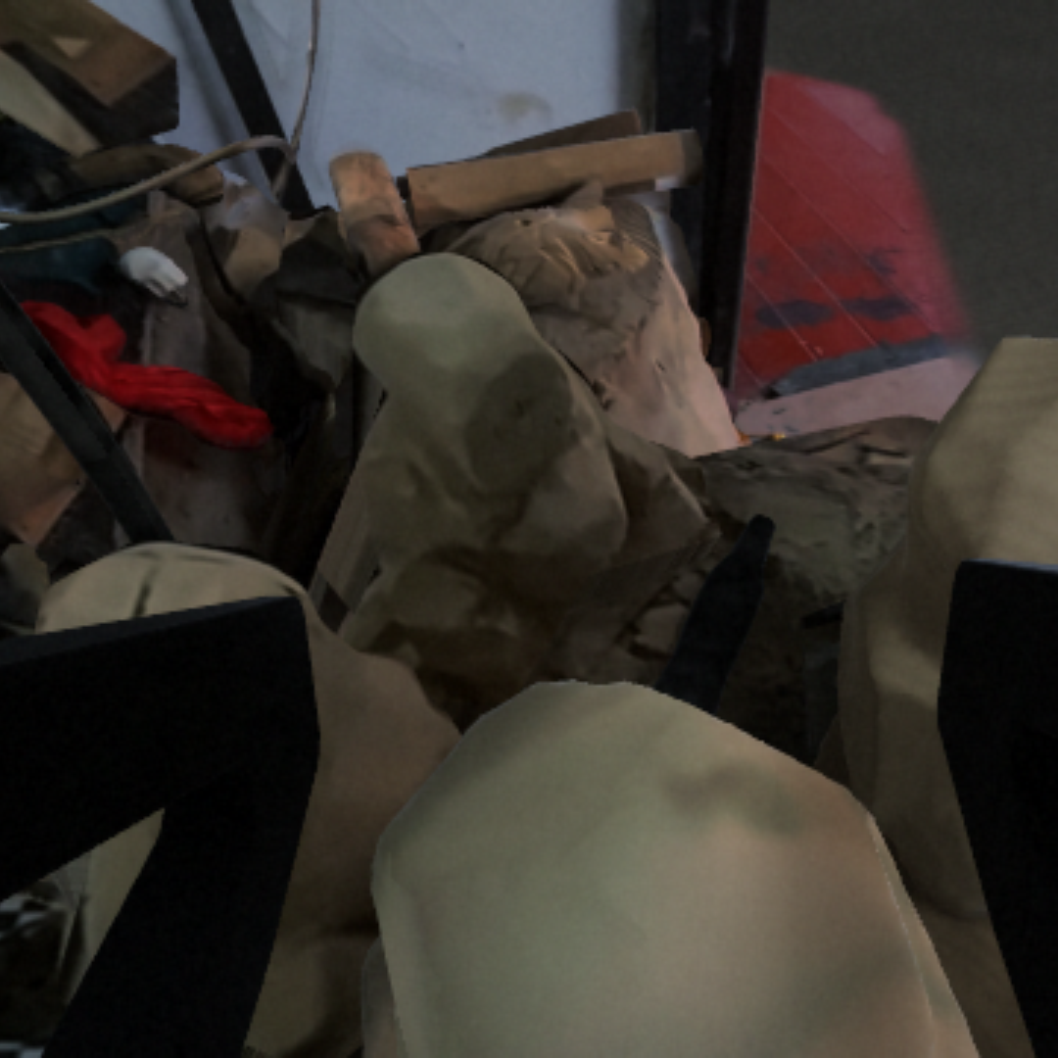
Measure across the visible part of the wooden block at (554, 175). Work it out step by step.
Physical span ≈ 22.2 cm
Opposite edges: (412, 196), (702, 154)
Span in the image = √((702 - 412)² + (196 - 154)²) = 293 px
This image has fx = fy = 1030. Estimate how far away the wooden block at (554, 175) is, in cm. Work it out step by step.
Distance = focal length × physical span / span in the image = 1030 × 22.2 / 293 = 78.0 cm
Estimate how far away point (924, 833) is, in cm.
23.7
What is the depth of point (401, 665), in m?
0.28
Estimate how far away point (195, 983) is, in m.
0.06
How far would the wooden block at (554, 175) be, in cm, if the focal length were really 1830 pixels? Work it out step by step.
Distance = focal length × physical span / span in the image = 1830 × 22.2 / 293 = 138.7 cm
